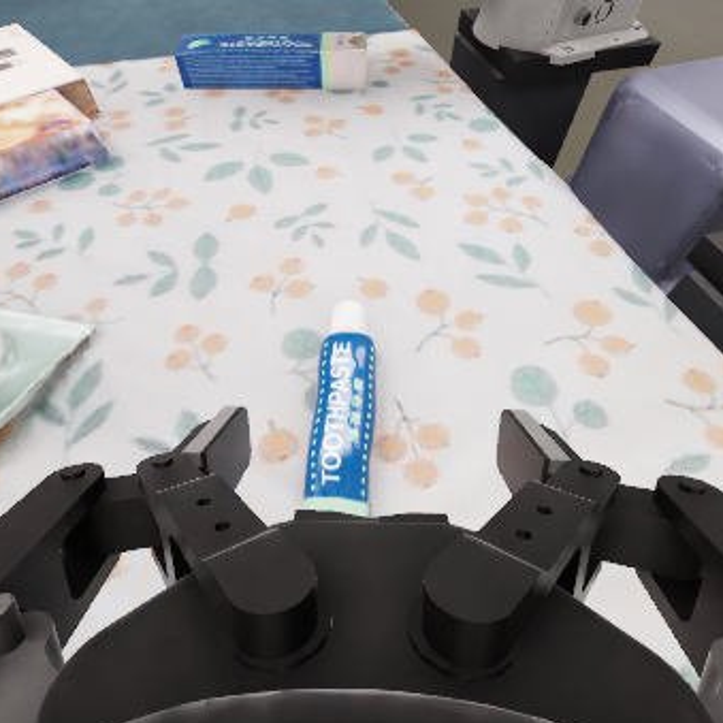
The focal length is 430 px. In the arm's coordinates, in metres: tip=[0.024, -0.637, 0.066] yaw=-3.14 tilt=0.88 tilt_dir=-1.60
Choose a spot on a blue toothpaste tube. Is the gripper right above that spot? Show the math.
Blue toothpaste tube: at (335, 463)
Going straight down, the gripper lands at: (364, 505)
Gap right in the image ≈ -0.016 m
Gap up in the image ≈ 0.019 m
Image right, in the arm's axes = (cos(yaw), sin(yaw)) = (cos(-3.14), sin(-3.14)) = (-1.000, -0.002)
Image up, in the arm's axes = (-sin(yaw), cos(yaw)) = (0.002, -1.000)
Move = gap right × image right + gap up × image up = -0.016 × (-1.000, -0.002) + 0.019 × (0.002, -1.000) = (0.016, -0.019) m
New position = tip + move = (0.024, -0.637) + (0.016, -0.019) = (0.040, -0.656) m
Length of the move = √(0.016² + (-0.019)²) = 0.025 m
Lined up (within 0.02 m)? 0.025 ≥ 0.02, so no
